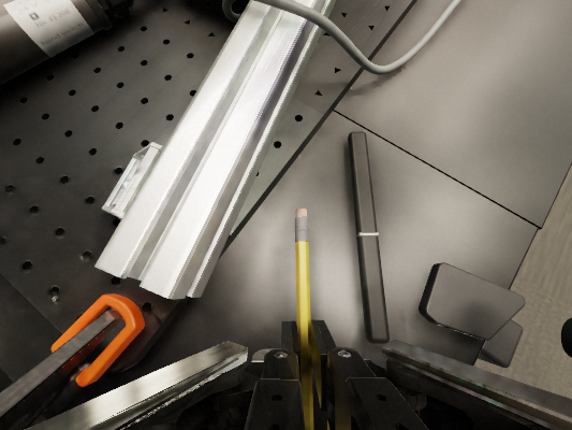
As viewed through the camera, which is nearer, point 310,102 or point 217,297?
point 217,297

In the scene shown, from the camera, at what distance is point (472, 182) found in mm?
172

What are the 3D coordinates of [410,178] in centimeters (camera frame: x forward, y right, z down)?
(17.3, 8.6, -2.5)

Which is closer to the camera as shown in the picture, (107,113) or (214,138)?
(214,138)

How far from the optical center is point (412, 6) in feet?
0.72

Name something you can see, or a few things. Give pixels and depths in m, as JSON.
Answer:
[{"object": "black pen", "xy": [380, 324], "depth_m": 0.139}, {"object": "light gray cable", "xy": [276, 3], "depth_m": 0.136}]

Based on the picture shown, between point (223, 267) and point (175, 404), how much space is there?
0.10 metres

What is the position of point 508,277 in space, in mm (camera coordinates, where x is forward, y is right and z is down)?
(154, 136, 38)

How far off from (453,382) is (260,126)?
12.7 cm

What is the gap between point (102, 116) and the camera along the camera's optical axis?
177 millimetres

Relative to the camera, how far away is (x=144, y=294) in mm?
142

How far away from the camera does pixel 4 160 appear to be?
6.59 inches

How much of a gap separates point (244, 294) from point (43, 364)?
95mm

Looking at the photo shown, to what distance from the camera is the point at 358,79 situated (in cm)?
19.7

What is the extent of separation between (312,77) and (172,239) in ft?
0.50

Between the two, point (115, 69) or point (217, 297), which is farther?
point (115, 69)

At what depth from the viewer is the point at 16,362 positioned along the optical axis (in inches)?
5.63

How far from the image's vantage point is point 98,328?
0.397ft
